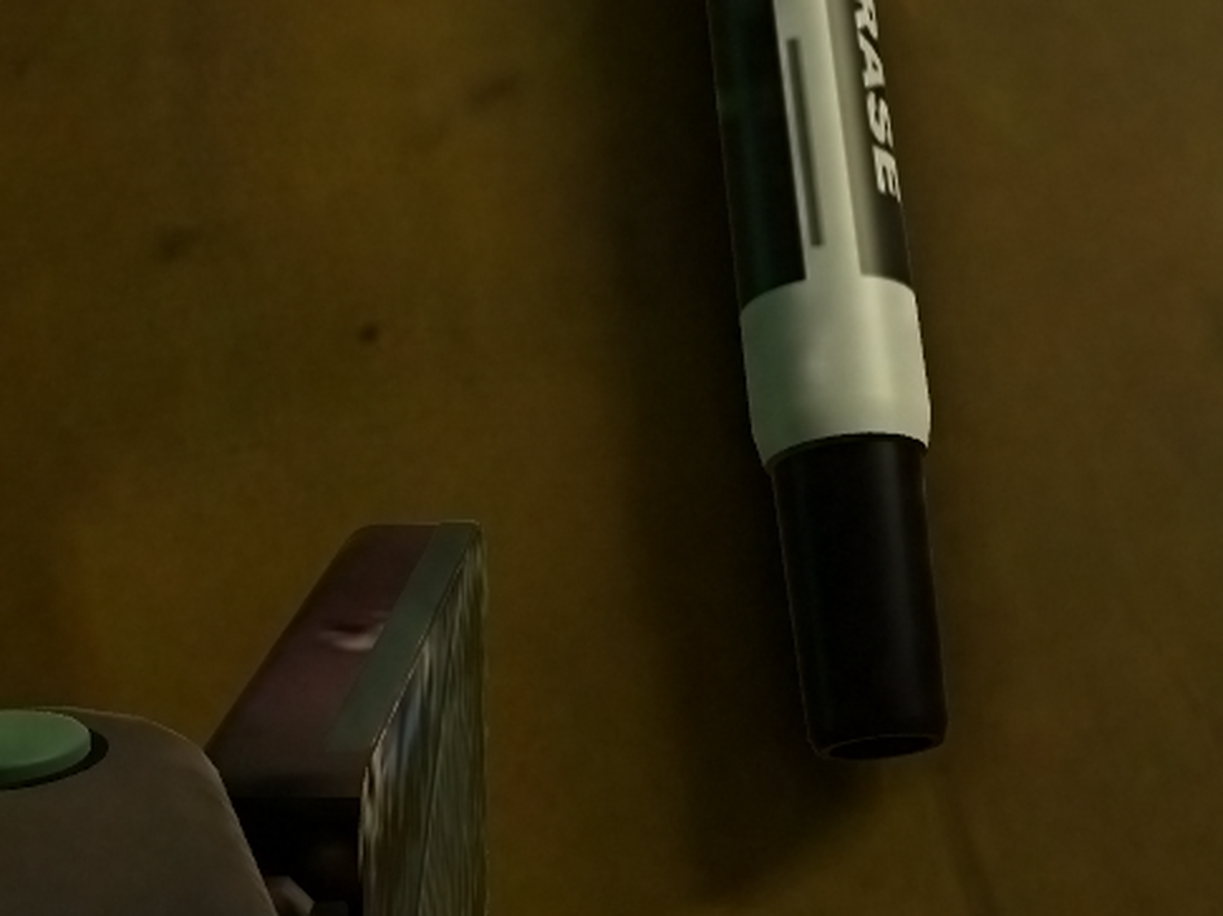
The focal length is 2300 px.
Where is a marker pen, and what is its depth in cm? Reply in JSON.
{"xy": [785, 129], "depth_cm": 22.2}
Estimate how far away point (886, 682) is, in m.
0.204
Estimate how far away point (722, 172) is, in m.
0.239
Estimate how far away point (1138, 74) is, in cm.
24.4
